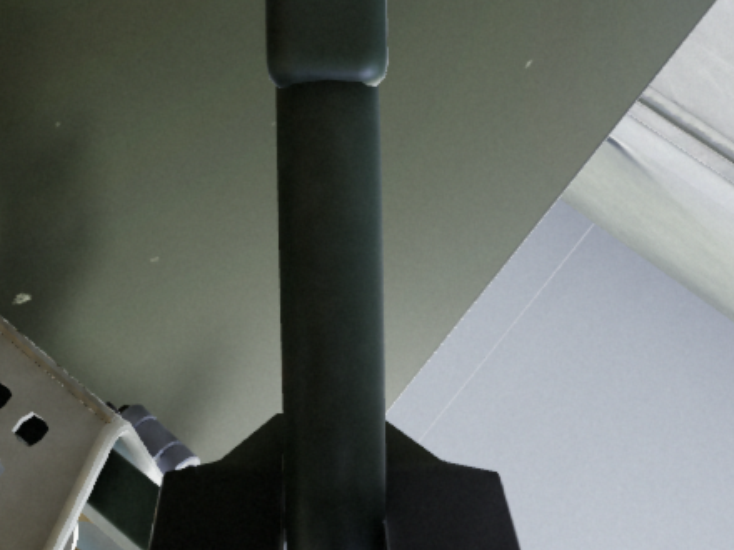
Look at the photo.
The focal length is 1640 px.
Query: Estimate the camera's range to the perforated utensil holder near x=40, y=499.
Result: 26.5 centimeters
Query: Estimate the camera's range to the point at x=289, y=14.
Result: 14.6 centimeters
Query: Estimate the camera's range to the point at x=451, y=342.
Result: 203.5 centimeters
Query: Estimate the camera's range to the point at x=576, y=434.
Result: 194.7 centimeters
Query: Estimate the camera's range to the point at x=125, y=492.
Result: 27.0 centimeters
